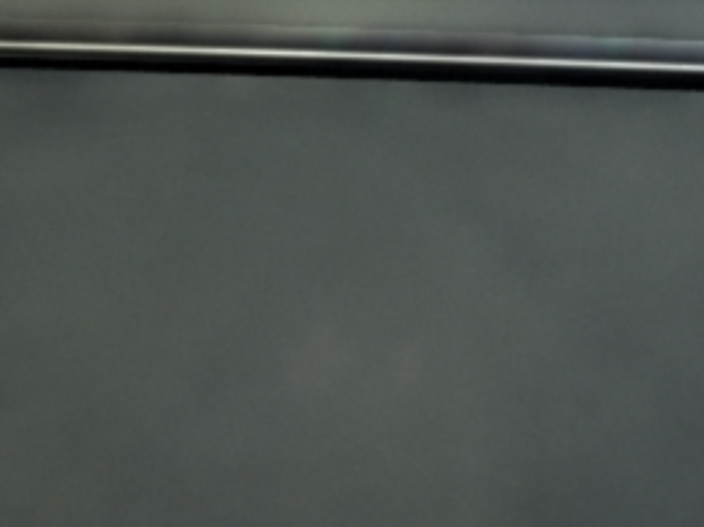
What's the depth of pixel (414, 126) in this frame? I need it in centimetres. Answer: Roughly 12.1 centimeters
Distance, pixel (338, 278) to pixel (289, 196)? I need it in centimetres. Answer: Roughly 0.6 centimeters
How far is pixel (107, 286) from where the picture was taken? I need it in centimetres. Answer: Roughly 11.4 centimeters
